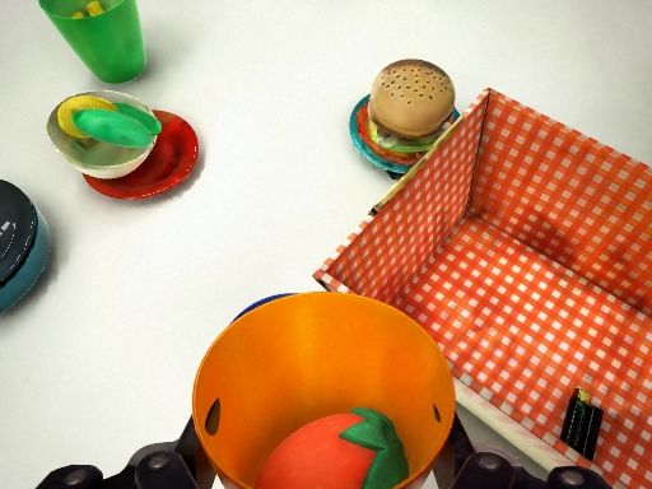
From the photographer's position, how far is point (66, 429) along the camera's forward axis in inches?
12.80

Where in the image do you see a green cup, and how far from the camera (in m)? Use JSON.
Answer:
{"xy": [122, 57], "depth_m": 0.454}

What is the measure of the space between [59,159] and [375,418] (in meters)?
0.382

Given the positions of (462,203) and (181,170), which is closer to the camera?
(462,203)

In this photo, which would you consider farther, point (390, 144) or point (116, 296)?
point (390, 144)

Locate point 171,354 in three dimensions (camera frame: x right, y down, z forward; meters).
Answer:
(-0.106, 0.076, 0.349)

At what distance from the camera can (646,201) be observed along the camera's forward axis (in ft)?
1.020

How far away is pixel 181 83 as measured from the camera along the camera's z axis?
48.3 centimetres

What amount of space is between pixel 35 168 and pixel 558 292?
0.432m

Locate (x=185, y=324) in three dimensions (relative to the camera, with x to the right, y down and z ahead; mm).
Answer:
(-100, 56, 361)

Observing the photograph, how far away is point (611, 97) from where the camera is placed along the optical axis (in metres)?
0.468

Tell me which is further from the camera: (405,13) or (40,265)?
(405,13)

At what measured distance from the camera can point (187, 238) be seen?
39.6cm

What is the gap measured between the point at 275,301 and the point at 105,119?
26.9cm

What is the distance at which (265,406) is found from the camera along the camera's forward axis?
7.74 inches

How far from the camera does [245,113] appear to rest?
18.21 inches

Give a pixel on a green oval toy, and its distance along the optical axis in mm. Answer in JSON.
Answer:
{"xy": [70, 117], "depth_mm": 386}

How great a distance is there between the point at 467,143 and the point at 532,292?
0.118m

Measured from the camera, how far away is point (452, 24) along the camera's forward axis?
52.2 cm
